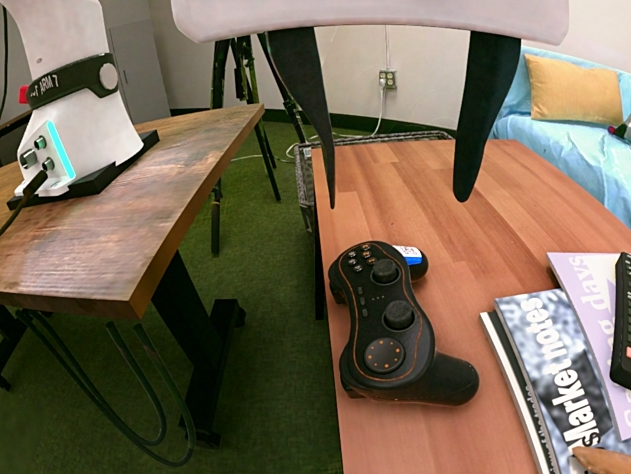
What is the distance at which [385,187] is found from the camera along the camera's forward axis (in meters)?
0.431

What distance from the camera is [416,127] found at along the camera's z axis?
5.922 ft

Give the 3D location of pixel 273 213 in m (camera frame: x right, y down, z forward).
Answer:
(-0.175, -0.098, 1.298)

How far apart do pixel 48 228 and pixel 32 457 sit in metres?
0.802

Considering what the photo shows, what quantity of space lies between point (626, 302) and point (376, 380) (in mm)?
236

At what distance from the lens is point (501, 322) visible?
0.221 metres

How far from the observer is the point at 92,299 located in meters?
0.164

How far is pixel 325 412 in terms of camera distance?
2.015 feet

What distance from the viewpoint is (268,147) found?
60.95 inches

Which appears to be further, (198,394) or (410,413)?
(198,394)

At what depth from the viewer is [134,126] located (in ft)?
1.847

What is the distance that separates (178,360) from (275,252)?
1.617ft

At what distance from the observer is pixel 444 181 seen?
431 mm

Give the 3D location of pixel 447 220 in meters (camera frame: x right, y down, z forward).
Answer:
(0.157, -0.020, 0.354)

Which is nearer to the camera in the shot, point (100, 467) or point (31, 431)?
point (100, 467)

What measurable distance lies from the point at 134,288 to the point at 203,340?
1.451ft

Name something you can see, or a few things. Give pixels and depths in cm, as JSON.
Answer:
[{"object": "plain yellow pillow", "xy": [569, 89], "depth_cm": 71.9}, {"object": "black gamepad", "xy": [381, 326], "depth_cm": 19.5}, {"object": "magazine", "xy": [581, 271], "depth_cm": 23.5}]

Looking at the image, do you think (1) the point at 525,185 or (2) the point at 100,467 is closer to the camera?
(1) the point at 525,185
